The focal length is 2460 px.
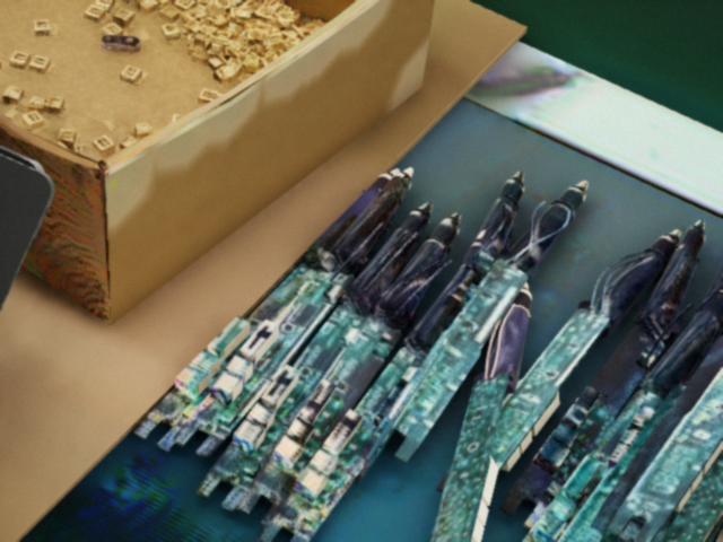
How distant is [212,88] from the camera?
0.91m

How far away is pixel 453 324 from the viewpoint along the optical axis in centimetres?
82.3

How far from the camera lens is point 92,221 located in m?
0.80

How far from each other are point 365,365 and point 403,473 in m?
0.04

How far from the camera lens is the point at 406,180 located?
871mm

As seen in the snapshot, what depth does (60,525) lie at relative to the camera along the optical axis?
0.77 m

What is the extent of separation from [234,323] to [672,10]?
0.25 m

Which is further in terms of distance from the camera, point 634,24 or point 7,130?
point 634,24

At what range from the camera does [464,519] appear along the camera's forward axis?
754mm

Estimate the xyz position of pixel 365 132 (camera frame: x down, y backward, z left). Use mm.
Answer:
(-51, -901, -1)

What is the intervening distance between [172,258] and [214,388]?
0.192ft

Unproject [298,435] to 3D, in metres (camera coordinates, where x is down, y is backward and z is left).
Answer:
(0.053, -0.786, 0.020)

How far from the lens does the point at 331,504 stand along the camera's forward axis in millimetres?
777

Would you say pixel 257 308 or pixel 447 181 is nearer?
pixel 257 308

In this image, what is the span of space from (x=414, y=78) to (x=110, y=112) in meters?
0.11

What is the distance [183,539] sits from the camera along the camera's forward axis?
2.524 ft

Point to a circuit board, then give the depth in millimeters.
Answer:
[241,385], 803 millimeters

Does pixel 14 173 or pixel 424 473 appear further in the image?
pixel 424 473
